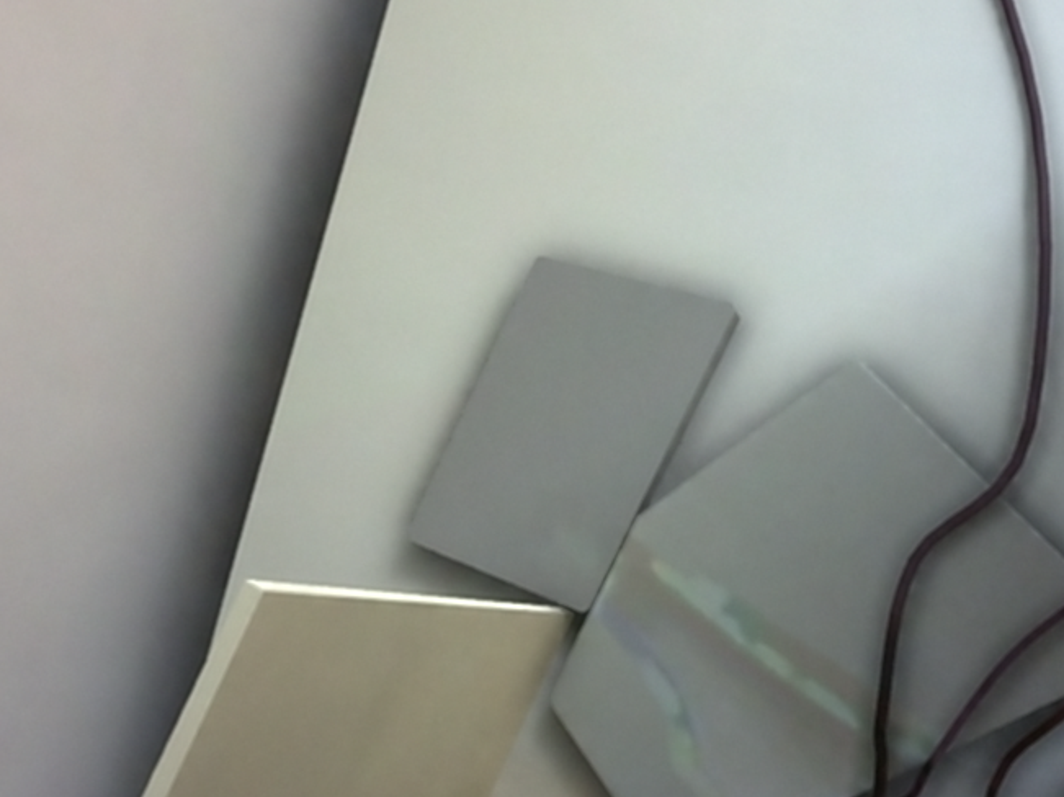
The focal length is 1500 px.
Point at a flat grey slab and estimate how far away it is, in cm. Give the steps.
Pixel: (718, 652)
Endpoints: (593, 769), (986, 483)
Apparent span = √((986 - 593)² + (769 - 483)²) = 486 px
Actual span ≈ 16.7 cm
Depth = focal length × actual span / apparent span = 1500 × 16.7 / 486 = 51.5 cm
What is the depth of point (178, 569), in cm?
66.9
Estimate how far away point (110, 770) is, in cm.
64.9
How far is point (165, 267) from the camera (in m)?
0.61
